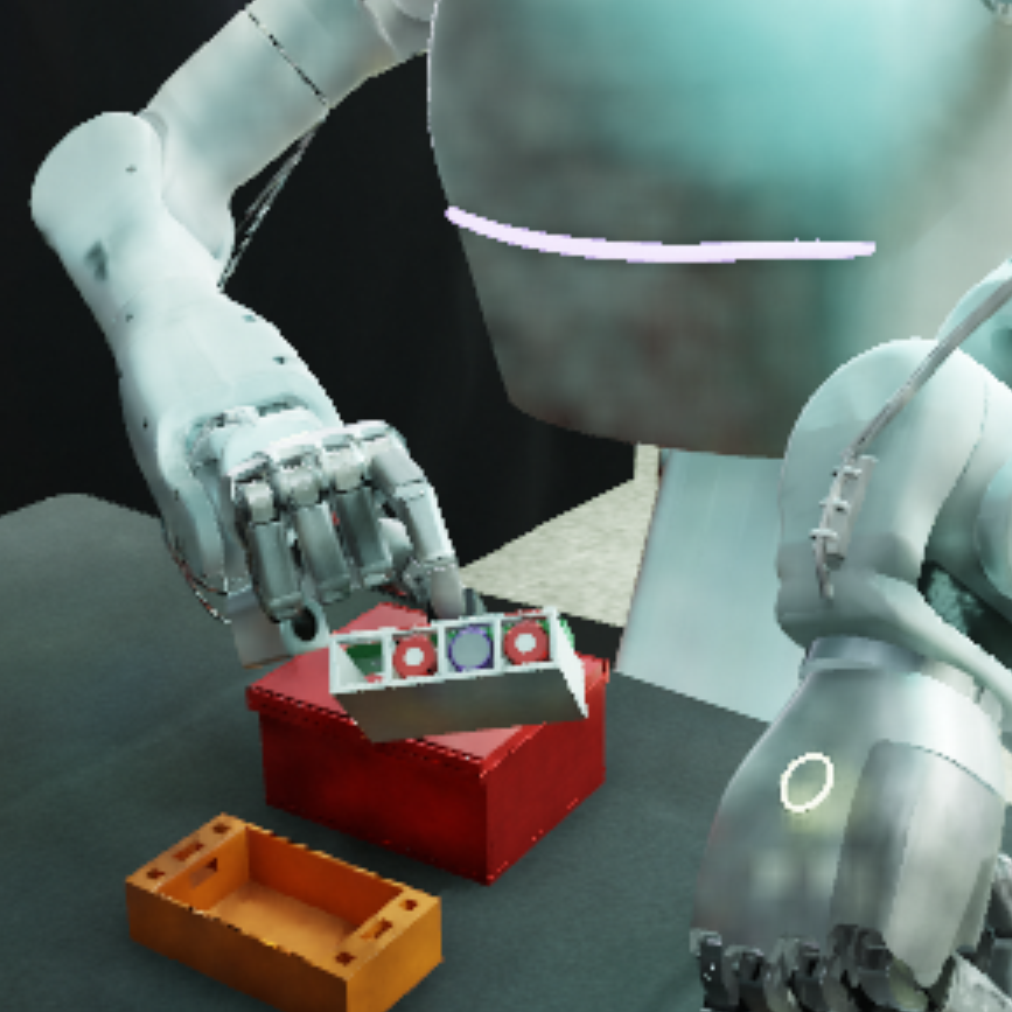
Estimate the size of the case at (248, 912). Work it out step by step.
Physical size ≈ 14.9 cm
Edge pixels: (140, 870), (418, 980)
Size in the image = √((418 - 140)² + (980 - 870)²) = 299 px
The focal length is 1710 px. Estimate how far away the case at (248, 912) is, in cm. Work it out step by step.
Depth = focal length · physical size / size in the image = 1710 · 14.9 / 299 = 85.2 cm
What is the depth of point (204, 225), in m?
1.169
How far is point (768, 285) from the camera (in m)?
0.930
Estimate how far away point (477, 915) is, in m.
0.868
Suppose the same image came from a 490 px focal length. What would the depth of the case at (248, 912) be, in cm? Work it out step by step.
Depth = focal length · physical size / size in the image = 490 · 14.9 / 299 = 24.4 cm
